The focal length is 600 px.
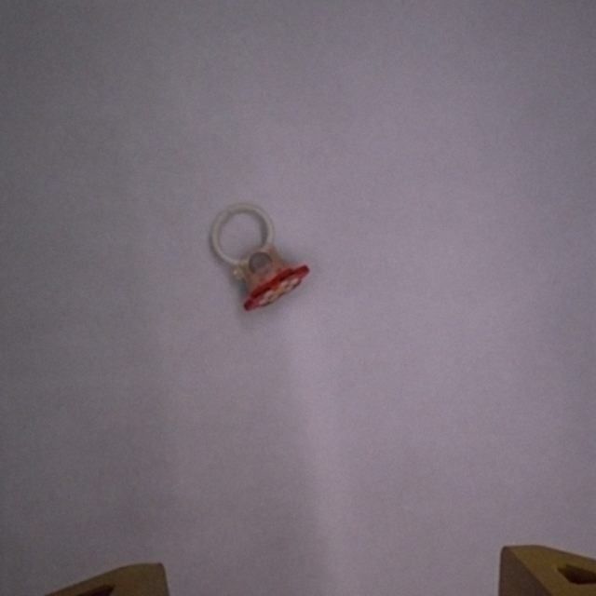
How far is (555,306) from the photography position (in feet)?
0.67

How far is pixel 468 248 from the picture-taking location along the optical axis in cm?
20.3

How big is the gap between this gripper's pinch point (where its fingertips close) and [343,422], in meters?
0.12

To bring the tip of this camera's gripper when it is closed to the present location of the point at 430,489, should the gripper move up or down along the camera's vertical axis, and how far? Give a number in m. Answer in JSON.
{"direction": "down", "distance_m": 0.023}

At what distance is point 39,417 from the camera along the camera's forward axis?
21.1 centimetres

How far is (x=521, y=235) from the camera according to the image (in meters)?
0.20

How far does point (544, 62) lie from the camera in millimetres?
200

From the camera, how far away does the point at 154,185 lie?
0.677 feet

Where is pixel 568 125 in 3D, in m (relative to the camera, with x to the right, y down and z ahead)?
(0.090, -0.057, 0.201)

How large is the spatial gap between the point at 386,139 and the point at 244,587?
16.2 centimetres

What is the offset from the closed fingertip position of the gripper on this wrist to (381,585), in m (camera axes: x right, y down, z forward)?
(0.024, 0.057, 0.118)

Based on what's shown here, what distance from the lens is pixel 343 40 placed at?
202mm

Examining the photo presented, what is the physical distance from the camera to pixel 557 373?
20.4cm

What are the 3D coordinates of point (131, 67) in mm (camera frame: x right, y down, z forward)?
(-56, -78, 205)

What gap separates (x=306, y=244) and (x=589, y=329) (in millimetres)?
99

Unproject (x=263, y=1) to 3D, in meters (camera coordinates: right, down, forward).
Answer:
(-0.012, -0.099, 0.202)

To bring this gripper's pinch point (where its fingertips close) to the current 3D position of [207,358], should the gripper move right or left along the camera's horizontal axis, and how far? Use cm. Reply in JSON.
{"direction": "left", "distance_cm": 3.6}

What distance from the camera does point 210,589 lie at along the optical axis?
21.2 cm

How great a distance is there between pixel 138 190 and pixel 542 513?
177mm

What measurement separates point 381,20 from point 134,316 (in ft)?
0.43

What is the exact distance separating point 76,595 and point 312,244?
0.14 meters

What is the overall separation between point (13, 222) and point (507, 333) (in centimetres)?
17.4
